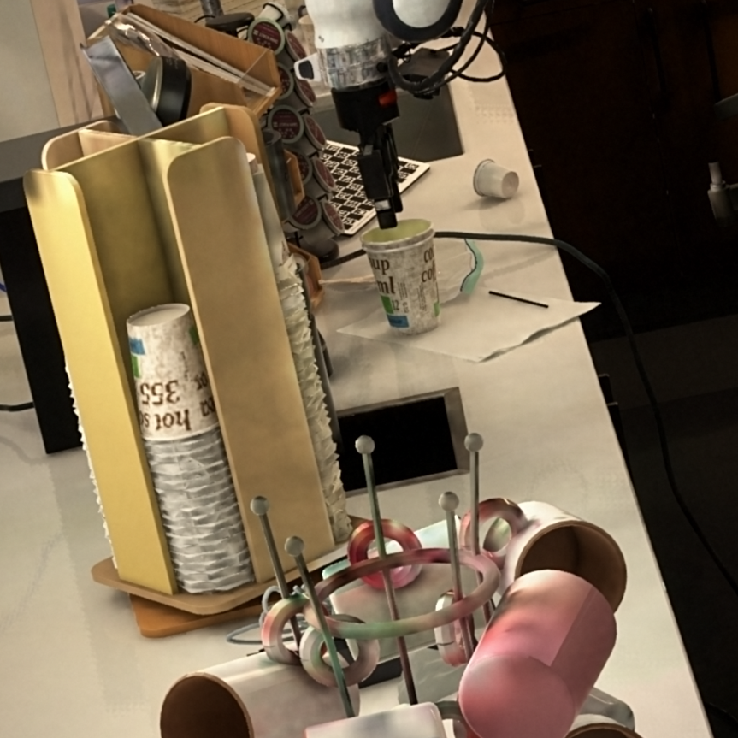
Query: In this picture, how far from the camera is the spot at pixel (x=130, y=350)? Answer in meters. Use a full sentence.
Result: The spot at pixel (x=130, y=350) has a depth from the camera of 3.3 meters.
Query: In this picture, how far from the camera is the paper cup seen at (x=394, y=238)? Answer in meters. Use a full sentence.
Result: The paper cup seen at (x=394, y=238) has a depth from the camera of 4.1 meters.
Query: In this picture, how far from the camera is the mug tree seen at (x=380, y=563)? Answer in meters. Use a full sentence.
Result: The mug tree seen at (x=380, y=563) has a depth from the camera of 2.5 meters.
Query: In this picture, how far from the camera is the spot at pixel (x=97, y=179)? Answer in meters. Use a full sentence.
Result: The spot at pixel (x=97, y=179) has a depth from the camera of 3.2 meters.
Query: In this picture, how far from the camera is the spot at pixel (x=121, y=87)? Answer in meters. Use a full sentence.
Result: The spot at pixel (x=121, y=87) has a depth from the camera of 3.8 meters.
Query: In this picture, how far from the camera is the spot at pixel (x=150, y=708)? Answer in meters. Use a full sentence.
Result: The spot at pixel (x=150, y=708) has a depth from the camera of 3.1 meters.
